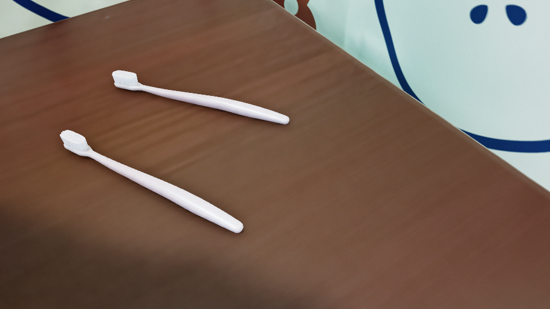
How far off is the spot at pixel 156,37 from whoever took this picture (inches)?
20.5
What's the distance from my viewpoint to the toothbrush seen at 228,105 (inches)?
16.2
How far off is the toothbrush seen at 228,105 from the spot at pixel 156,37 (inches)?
6.7
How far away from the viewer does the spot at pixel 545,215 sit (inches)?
12.7
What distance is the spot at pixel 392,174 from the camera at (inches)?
14.0
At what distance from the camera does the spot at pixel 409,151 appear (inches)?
14.7
